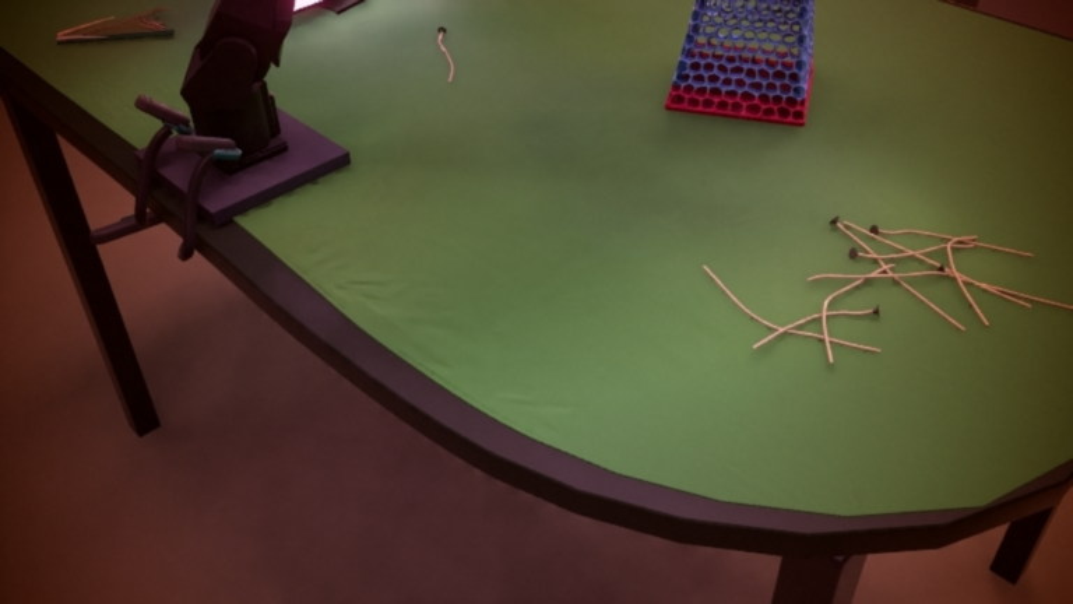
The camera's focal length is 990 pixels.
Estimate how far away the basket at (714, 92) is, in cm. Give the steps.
True size ≈ 12.6 cm
Edge pixels: (682, 48), (811, 64)
Size in the image = √((811 - 682)² + (64 - 48)²) = 130 px
Depth = focal length · true size / size in the image = 990 · 12.6 / 130 = 96.0 cm
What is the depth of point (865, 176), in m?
0.89
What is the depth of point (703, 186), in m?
0.88
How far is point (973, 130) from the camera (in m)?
0.95
